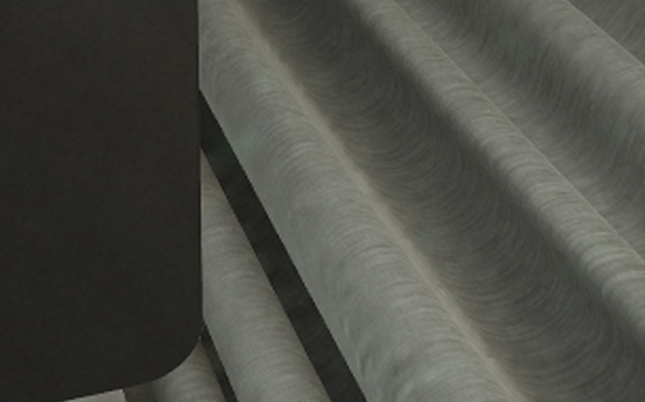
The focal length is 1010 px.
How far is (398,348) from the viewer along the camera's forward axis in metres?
0.487

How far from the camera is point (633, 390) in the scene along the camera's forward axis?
22.65 inches

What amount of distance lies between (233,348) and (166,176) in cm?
30.7

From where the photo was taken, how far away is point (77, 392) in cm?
31.0

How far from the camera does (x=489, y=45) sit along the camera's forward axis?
810mm

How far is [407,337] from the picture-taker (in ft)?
1.599

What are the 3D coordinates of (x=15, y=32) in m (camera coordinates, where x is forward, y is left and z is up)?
(0.238, 0.073, 0.040)

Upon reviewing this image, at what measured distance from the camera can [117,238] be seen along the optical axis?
283mm

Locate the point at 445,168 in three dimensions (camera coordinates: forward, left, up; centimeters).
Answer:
(73.8, -8.7, 2.3)

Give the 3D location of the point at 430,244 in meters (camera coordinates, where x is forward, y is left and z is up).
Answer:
(0.684, -0.071, -0.029)

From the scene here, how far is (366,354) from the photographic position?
508 mm

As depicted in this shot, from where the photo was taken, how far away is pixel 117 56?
0.252 m

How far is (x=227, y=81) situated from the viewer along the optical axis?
2.210 feet
